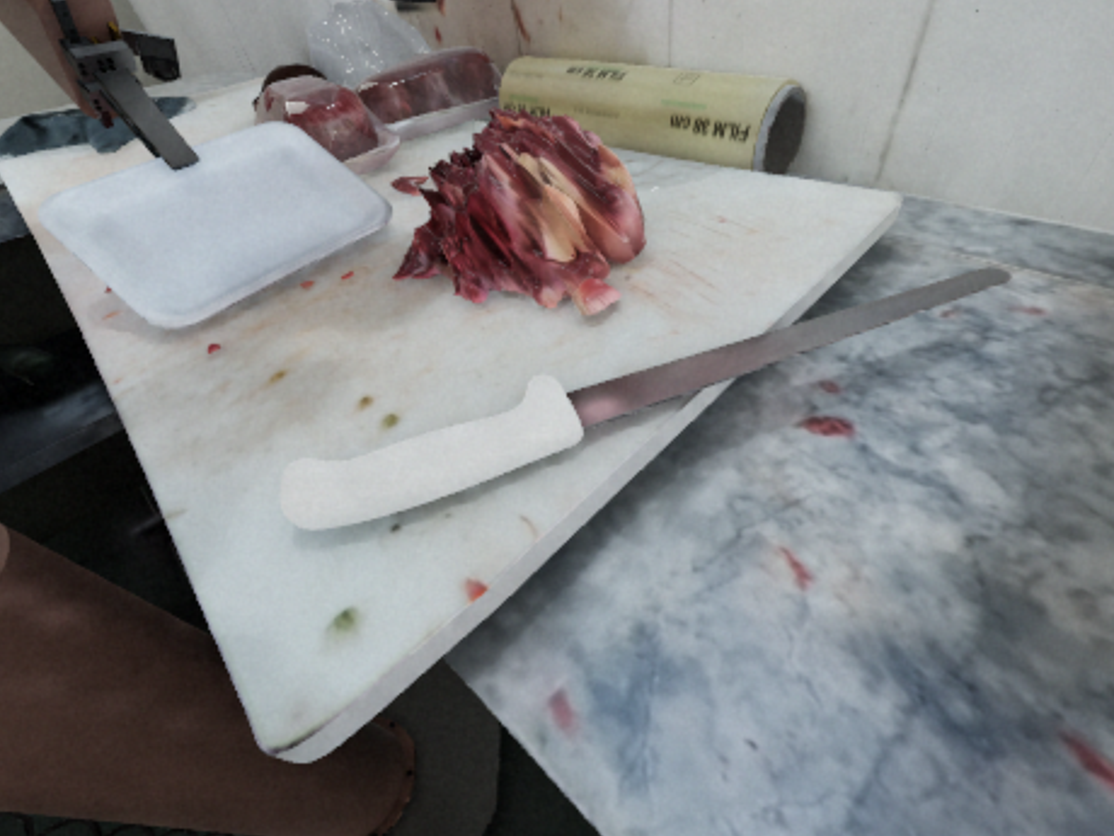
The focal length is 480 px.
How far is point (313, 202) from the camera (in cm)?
44.5
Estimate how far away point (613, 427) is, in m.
0.241
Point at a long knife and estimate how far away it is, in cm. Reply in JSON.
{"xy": [446, 456], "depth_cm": 21.1}
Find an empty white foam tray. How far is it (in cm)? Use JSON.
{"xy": [233, 236], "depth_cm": 40.9}
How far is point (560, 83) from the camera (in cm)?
56.5
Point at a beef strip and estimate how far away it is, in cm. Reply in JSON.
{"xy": [507, 187], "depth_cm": 32.8}
